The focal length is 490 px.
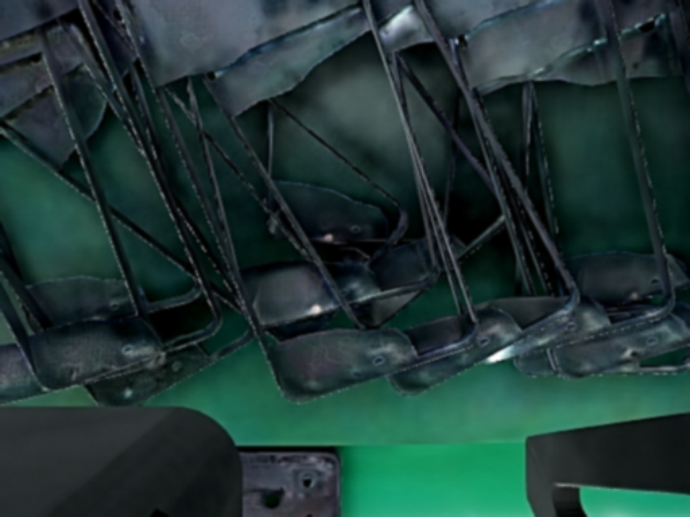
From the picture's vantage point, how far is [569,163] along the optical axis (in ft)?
0.687

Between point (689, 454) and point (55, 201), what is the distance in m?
0.230

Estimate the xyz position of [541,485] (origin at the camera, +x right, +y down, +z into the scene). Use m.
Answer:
(0.042, 0.049, 0.106)

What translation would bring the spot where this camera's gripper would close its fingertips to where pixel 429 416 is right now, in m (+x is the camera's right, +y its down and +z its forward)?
(0.047, 0.025, 0.115)

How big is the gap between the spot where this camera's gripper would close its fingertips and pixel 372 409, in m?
0.118

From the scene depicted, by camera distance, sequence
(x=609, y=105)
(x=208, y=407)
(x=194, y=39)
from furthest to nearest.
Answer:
(x=208, y=407), (x=609, y=105), (x=194, y=39)

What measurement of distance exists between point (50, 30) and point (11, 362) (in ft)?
0.433

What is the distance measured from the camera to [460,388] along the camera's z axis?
0.228 m

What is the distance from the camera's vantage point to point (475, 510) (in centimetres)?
25.4

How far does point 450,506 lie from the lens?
0.253 meters

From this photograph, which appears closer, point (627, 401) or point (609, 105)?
point (609, 105)

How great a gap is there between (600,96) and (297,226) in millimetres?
138

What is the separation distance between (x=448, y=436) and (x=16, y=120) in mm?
229

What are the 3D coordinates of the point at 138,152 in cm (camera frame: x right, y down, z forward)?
(-8.8, -4.5, 20.8)

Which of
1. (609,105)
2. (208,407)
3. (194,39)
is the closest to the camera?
(194,39)

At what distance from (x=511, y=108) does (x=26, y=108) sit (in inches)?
7.66

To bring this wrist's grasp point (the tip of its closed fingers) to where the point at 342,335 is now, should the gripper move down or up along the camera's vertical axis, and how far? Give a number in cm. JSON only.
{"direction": "up", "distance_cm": 2.0}

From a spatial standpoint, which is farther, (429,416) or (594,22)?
(429,416)

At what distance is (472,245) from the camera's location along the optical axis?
0.199 meters

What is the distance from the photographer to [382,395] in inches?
8.98

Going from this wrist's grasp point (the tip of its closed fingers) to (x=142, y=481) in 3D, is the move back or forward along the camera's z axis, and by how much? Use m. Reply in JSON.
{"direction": "back", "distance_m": 0.087}

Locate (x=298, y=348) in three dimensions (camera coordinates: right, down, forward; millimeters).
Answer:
(-18, 34, 185)

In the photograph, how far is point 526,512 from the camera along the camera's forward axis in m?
0.254

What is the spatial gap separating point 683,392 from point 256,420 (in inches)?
7.84

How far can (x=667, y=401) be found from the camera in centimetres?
22.9

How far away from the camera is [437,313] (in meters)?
0.221

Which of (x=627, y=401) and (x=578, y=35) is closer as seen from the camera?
(x=578, y=35)
